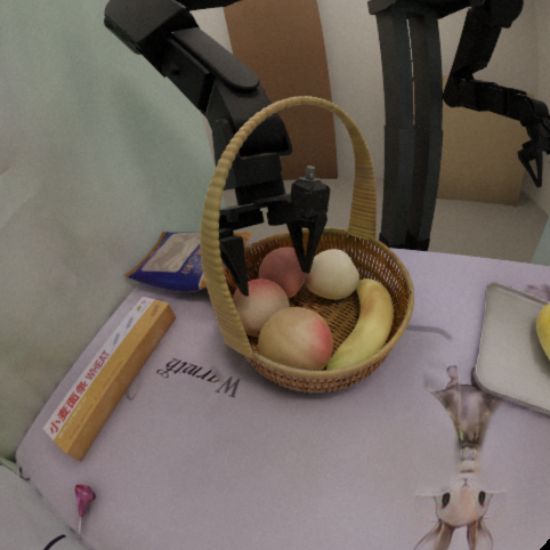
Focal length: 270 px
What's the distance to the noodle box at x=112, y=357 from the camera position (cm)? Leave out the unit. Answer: 33.6
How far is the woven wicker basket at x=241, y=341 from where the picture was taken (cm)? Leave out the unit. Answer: 25.0
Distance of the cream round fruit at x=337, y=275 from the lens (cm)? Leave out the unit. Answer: 36.7
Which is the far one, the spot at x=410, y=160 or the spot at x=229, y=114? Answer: spot at x=410, y=160
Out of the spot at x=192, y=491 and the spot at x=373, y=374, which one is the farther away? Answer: spot at x=373, y=374
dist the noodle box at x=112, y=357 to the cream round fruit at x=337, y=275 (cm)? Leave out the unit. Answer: 34.2
